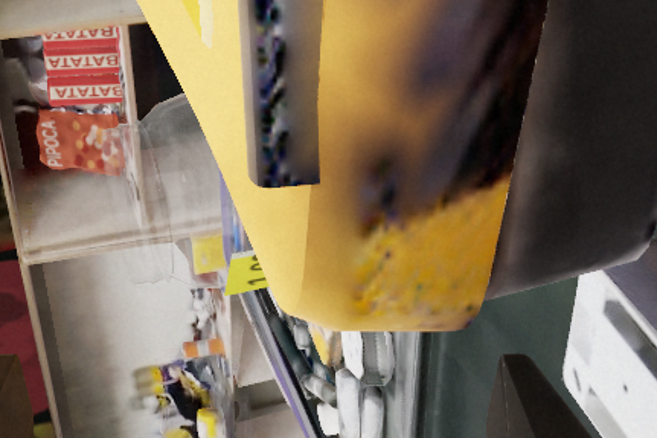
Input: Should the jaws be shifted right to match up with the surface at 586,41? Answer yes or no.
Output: yes
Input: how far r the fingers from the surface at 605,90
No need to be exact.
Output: 0.05 metres
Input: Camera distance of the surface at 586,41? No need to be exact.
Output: 0.12 metres
